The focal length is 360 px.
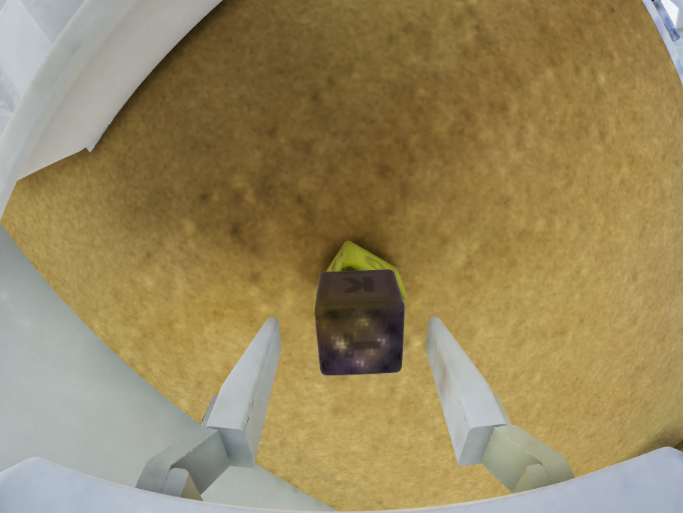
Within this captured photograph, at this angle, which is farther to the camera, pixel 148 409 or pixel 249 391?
pixel 148 409

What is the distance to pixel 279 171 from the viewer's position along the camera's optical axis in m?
0.194

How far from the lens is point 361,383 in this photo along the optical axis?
24.7cm

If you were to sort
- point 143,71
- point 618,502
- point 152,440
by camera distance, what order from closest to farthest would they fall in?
1. point 618,502
2. point 143,71
3. point 152,440

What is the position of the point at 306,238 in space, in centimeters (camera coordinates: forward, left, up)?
(20.8, 2.0, 1.1)

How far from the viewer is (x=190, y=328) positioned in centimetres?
23.1

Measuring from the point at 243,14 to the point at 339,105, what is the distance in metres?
0.076

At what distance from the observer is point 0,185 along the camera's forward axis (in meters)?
0.093

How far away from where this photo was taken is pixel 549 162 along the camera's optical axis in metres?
0.189

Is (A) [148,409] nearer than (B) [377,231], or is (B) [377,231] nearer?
(B) [377,231]

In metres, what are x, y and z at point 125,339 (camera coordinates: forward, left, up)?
(0.237, 0.164, -0.062)

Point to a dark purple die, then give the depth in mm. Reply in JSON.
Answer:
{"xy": [354, 331], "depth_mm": 145}

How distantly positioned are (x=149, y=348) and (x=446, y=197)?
23.0 centimetres

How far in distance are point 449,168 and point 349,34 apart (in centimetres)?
9.1

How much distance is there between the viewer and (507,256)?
0.212 metres

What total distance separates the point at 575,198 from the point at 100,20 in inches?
10.02

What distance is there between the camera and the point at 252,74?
0.175 meters

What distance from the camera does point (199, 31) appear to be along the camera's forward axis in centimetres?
16.4
